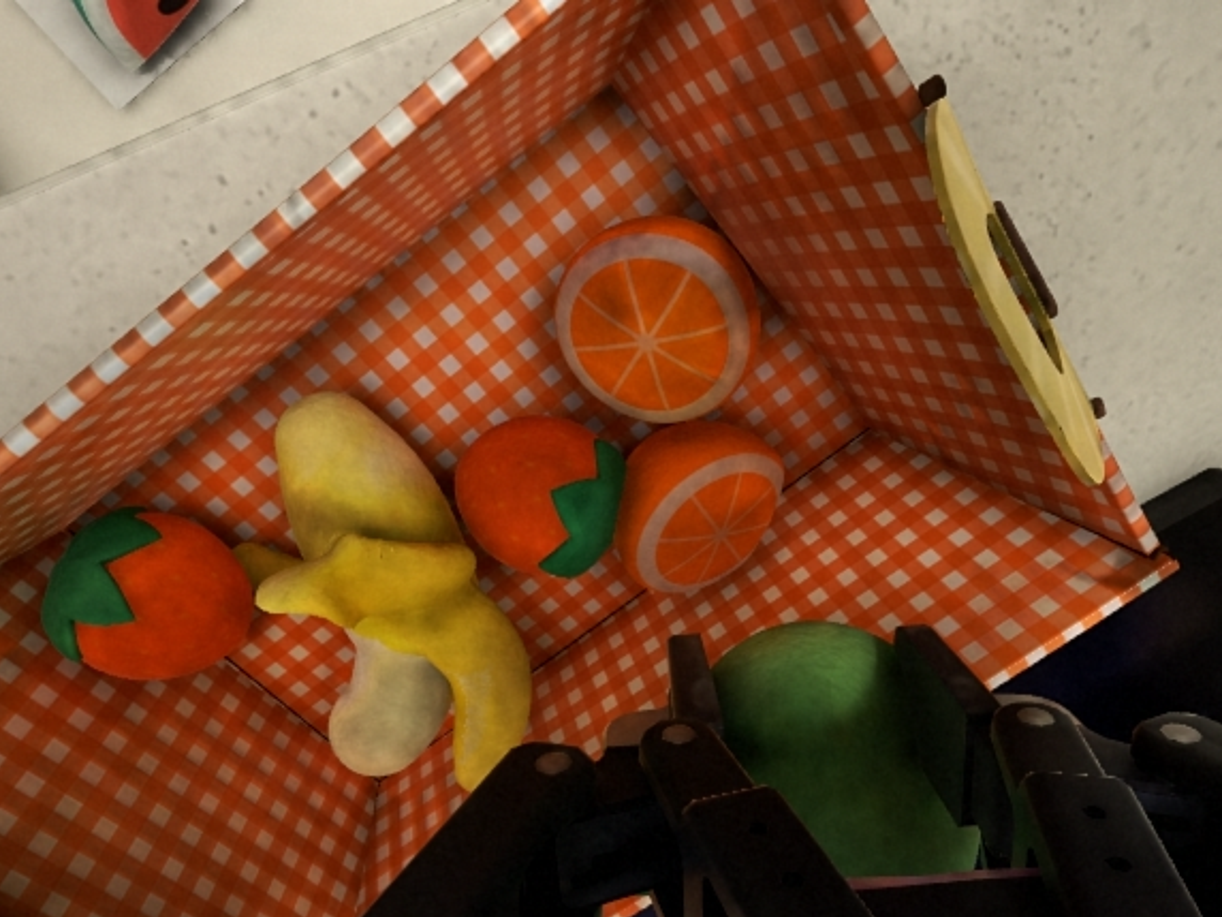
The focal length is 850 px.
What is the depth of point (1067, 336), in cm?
28.5
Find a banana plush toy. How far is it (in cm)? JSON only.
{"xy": [398, 586], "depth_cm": 22.0}
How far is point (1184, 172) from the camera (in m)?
0.27
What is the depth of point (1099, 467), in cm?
16.9
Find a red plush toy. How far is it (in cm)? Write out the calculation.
Position in the image: (131, 565)
Edge pixels: (130, 679), (171, 515)
Apparent span = √((171 - 130)² + (679 - 515)²) = 169 px
Real span ≈ 4.5 cm
Depth = focal length × real span / apparent span = 850 × 4.5 / 169 = 22.6 cm
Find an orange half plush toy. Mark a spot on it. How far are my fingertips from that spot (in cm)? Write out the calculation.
Where the fingertips would meet: pixel (795, 673), depth ≈ 17.4 cm
Orange half plush toy: pixel (667, 509), depth ≈ 23.4 cm
Forward = object depth - fingertip depth = 23.4 - 17.4 = 6.0 cm
Right of the fingertips ≈ -2.5 cm
Down from the fingertips ≈ -3.3 cm
Total distance = √(forward² + right² + down²) = √(6.0² + (-2.5)² + (-3.3)²) = 7.3 cm
